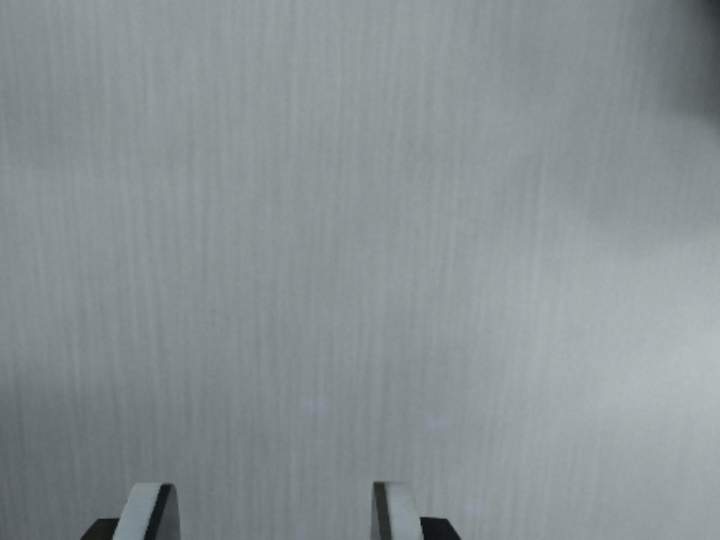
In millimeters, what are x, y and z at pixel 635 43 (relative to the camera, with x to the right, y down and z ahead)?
(78, -65, 204)

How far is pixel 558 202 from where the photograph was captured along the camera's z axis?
21.8cm

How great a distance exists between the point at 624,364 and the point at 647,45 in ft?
0.323

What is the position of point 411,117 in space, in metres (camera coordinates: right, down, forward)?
(0.015, -0.046, 0.211)

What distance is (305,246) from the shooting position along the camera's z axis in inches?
8.81

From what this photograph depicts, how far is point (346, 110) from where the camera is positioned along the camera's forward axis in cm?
21.1

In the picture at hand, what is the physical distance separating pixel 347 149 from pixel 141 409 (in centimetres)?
11.4

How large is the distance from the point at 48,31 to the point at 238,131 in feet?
0.208

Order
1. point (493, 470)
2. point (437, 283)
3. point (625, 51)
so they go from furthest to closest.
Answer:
point (493, 470)
point (437, 283)
point (625, 51)

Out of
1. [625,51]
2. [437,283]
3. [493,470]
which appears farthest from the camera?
[493,470]

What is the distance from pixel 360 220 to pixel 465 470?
9.4 centimetres

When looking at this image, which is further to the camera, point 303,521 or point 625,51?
point 303,521

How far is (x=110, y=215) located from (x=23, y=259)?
0.034 m

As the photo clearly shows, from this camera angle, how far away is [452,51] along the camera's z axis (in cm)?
20.5

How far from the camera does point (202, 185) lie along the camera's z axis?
218mm

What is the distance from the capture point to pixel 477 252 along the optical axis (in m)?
0.224

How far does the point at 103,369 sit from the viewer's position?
0.781 feet

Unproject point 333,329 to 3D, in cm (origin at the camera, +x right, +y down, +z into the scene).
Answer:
(-0.9, 1.9, 23.2)

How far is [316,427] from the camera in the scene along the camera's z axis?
0.798ft

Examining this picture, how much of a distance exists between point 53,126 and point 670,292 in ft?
0.647

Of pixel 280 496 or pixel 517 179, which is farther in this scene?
pixel 280 496

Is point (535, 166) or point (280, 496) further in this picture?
point (280, 496)

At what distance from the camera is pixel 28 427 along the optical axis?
0.805 ft
